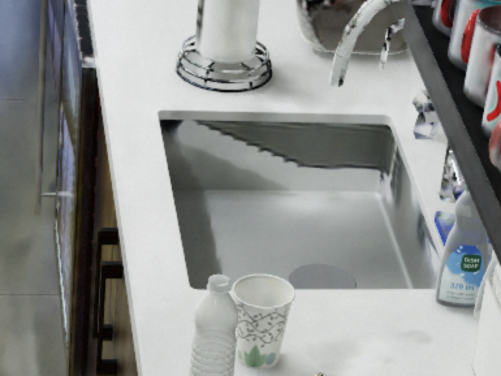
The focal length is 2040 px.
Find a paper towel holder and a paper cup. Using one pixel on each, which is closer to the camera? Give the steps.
Paper towel holder: pixel (182, 48), depth ≈ 362.4 cm
Paper cup: pixel (257, 322), depth ≈ 283.1 cm
Comparison: 283.1 < 362.4
Closer: paper cup
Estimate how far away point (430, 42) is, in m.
2.359
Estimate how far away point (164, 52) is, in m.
3.686
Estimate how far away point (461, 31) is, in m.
2.284
